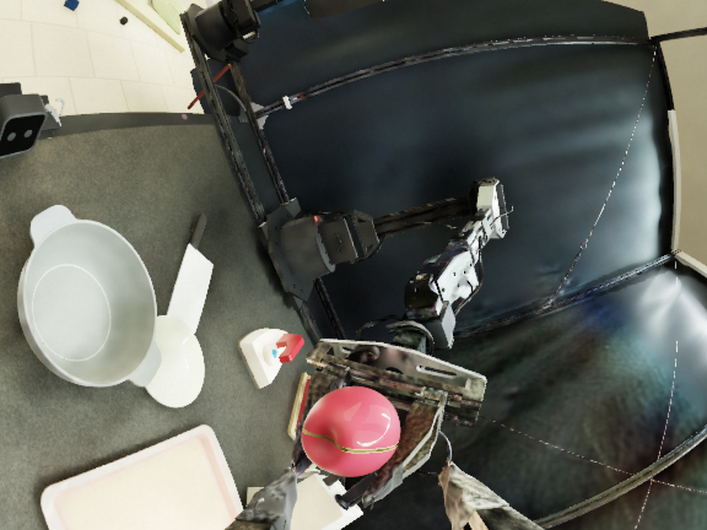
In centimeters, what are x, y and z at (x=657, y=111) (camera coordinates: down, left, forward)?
(-49.4, -97.0, 54.3)

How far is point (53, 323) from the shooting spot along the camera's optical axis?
0.512 feet

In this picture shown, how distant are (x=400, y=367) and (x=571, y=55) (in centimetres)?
91.0

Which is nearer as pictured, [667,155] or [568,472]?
[568,472]

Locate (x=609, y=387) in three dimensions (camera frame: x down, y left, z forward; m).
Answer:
(0.276, -0.583, 0.489)

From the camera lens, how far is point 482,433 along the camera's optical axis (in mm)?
553

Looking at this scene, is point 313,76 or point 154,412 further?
point 313,76

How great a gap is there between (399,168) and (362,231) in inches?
10.60

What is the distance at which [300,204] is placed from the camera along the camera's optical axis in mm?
807

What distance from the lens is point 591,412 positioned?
464 millimetres

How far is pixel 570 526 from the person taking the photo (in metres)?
0.287

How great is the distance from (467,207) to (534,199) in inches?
11.62

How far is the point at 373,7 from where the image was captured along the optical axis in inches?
23.92

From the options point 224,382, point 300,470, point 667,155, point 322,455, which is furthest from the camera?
point 667,155

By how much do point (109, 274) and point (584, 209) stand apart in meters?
1.039

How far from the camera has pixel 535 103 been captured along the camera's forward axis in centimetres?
61.1

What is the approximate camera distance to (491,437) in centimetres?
53.6
